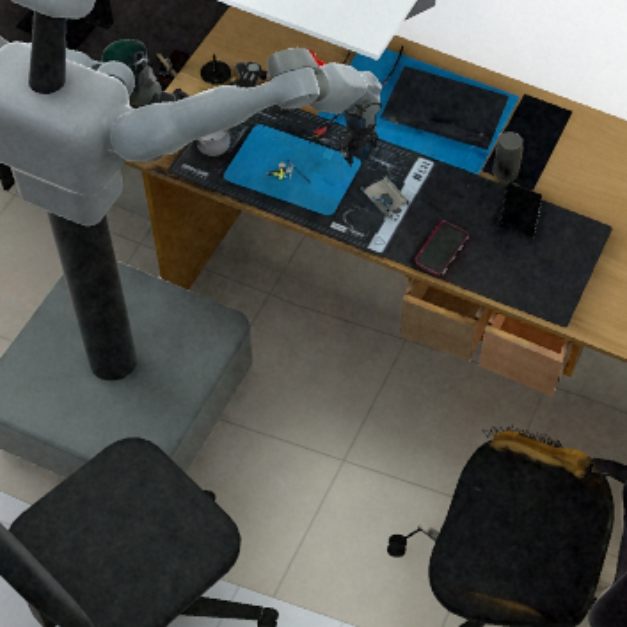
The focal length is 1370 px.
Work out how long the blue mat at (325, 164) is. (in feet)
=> The maximum extent of the blue mat at (325, 164) is roughly 1.0 ft.
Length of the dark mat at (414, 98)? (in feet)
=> Measured along its longest side, the dark mat at (414, 98) is about 1.0 ft.
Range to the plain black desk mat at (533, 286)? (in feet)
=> The camera is separated from the plain black desk mat at (533, 286) by 11.0 ft.
